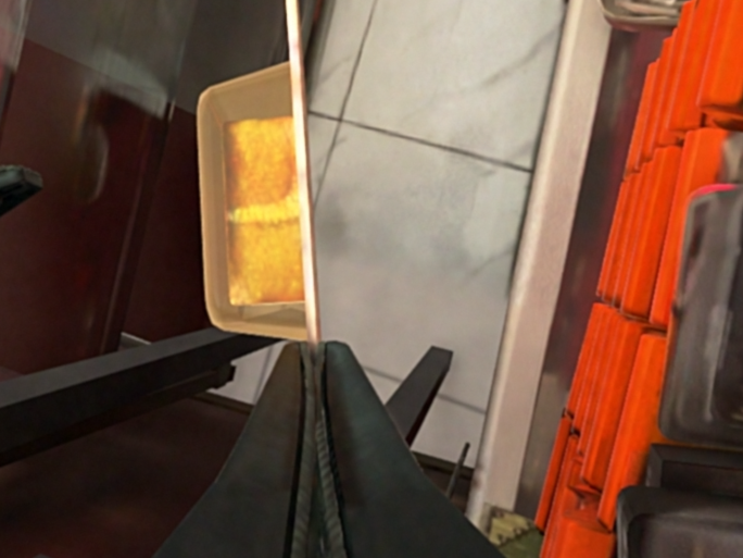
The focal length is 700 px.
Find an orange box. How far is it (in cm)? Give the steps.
Location: (656, 181)
Opposite edges: (633, 316), (660, 148)
Size in pixels = √((660 − 633)² + (316 − 148)²) = 170 px
True size ≈ 6.7 cm
Distance from the camera = focal length × true size / size in pixels = 700 × 6.7 / 170 = 27.6 cm
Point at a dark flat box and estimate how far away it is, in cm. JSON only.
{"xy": [704, 475], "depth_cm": 20.5}
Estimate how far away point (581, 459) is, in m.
0.329
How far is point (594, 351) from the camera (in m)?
0.364
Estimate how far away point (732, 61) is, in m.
0.229
